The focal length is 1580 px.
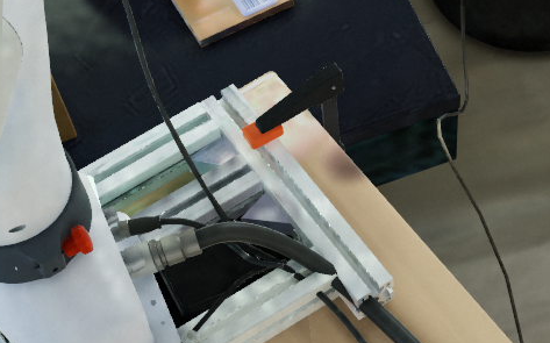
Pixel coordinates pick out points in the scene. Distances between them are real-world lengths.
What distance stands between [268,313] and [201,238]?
90 mm

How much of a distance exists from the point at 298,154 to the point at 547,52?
986 mm

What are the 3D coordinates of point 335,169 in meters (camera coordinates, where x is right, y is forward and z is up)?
(0.057, 1.486, 0.002)

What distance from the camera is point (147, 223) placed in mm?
1366

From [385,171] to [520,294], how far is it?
34.4cm

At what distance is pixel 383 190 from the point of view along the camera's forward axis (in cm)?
227.9

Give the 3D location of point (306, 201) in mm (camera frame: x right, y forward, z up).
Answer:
(29, 1438, -27)

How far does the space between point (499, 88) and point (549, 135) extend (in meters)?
0.109

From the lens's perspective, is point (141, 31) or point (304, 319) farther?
point (141, 31)

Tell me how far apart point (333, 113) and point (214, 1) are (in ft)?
1.620

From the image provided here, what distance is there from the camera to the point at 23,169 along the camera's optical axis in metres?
1.190

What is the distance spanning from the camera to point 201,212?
142.8cm

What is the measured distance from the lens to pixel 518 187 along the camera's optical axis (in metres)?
2.264

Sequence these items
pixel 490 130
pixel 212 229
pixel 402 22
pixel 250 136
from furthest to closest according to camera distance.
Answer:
pixel 490 130
pixel 402 22
pixel 250 136
pixel 212 229

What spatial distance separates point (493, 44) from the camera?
2.393 m

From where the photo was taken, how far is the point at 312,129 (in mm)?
1513

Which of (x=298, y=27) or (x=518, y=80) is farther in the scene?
(x=518, y=80)

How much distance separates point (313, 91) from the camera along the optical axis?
1.448m

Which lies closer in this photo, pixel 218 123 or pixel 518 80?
pixel 218 123

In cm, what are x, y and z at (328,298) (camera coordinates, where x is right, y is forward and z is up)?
(4.7, 138.0, -11.1)

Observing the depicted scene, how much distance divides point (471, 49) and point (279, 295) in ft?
3.650

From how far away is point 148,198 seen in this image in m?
1.485

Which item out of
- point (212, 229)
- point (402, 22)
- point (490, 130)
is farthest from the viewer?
point (490, 130)
